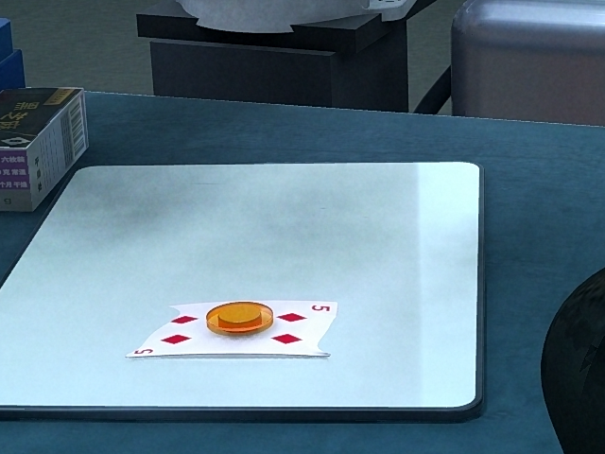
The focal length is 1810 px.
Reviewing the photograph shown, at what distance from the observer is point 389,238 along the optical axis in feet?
2.897

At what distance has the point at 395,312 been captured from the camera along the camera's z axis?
799mm

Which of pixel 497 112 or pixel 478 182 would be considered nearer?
pixel 478 182

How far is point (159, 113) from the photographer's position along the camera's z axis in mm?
1115

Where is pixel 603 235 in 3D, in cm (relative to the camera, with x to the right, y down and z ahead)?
(14.7, 0.4, 88.9)

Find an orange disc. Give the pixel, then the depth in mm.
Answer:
(253, 318), 779 mm

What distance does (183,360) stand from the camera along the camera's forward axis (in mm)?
762

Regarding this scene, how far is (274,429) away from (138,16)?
63.5cm

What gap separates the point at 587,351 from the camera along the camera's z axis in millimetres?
493

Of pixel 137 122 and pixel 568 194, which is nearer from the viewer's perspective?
pixel 568 194

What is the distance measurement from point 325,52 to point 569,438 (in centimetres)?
75.8

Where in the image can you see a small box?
(25, 153)

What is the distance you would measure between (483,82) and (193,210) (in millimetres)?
364

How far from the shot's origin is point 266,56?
4.096ft

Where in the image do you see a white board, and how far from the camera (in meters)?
[52,309], 0.819 meters

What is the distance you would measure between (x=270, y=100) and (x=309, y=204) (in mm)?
336

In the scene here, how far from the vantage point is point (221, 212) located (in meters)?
0.929

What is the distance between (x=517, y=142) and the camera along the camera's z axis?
1.030 metres

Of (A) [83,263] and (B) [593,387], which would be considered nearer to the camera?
(B) [593,387]

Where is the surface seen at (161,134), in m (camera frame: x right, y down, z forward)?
(-0.084, -0.055, 1.073)
